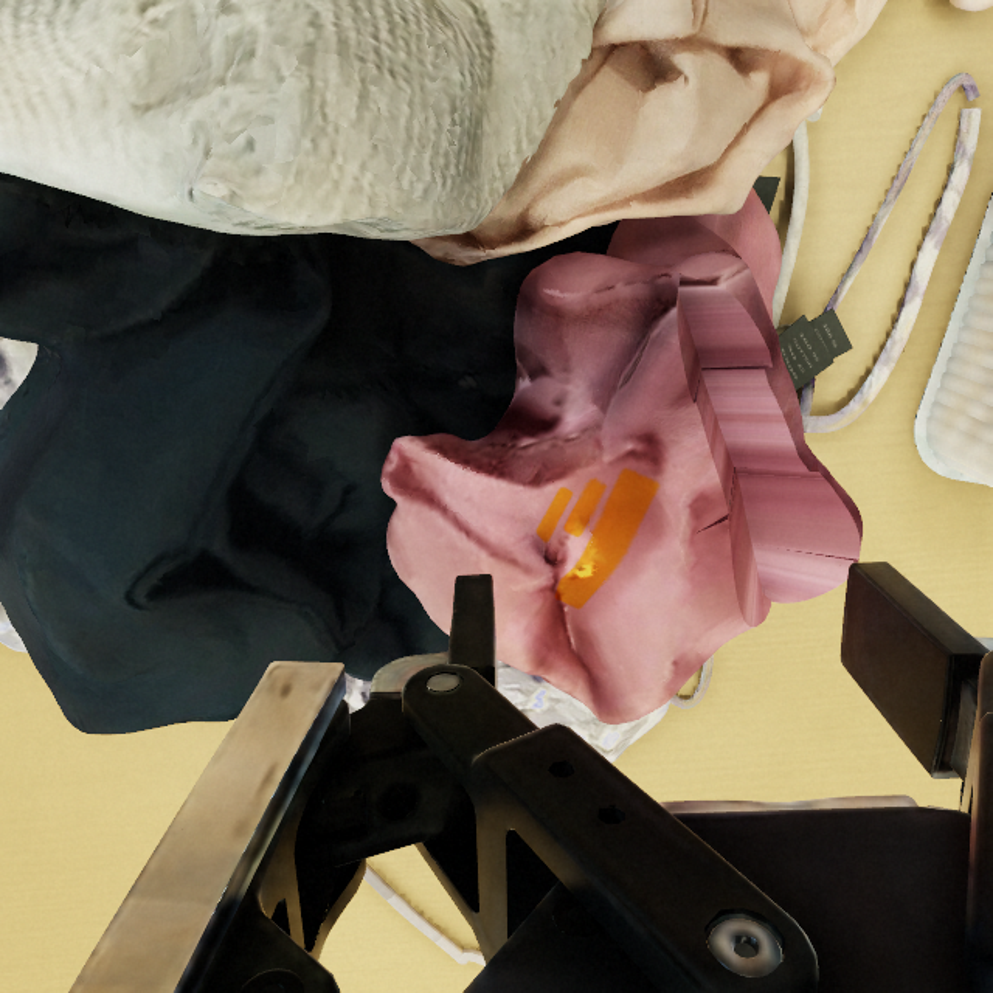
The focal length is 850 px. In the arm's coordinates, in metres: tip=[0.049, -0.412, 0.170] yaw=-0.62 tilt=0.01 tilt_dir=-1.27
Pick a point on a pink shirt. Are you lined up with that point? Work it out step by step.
Pink shirt: at (577, 495)
Where the gripper would land: (602, 466)
Offset right in the image ≈ -0.008 m
Offset up in the image ≈ -0.008 m
Image right, in the arm's axes = (cos(yaw), sin(yaw)) = (cos(-0.62), sin(-0.62)) = (0.814, -0.581)
Image up, in the arm's axes = (-sin(yaw), cos(yaw)) = (0.581, 0.814)
Move = offset right * image right + offset up * image up = -0.008 * (0.814, -0.581) + (-0.008) * (0.581, 0.814) = (-0.011, -0.002) m
Goal = tip + move = (0.049, -0.412) + (-0.011, -0.002) = (0.038, -0.414) m
Length of the move = sqrt((-0.011)^2 + (-0.002)^2) = 0.011 m
Lined up (within 0.02 m)? 0.011 < 0.02, so yes
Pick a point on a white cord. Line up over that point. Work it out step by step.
White cord: at (801, 168)
Where the gripper would land: (602, 466)
Offset right in the image ≈ 0.087 m
Offset up in the image ≈ 0.084 m
Image right, in the arm's axes = (cos(yaw), sin(yaw)) = (cos(-0.62), sin(-0.62)) = (0.814, -0.581)
Image up, in the arm's axes = (-sin(yaw), cos(yaw)) = (0.581, 0.814)
Move = offset right * image right + offset up * image up = 0.087 * (0.814, -0.581) + 0.084 * (0.581, 0.814) = (0.120, 0.018) m
Goal = tip + move = (0.049, -0.412) + (0.120, 0.018) = (0.169, -0.394) m
Length of the move = sqrt(0.120^2 + 0.018^2) = 0.121 m
Lined up before the move (within 0.02 m)? 0.121 >= 0.02, so no
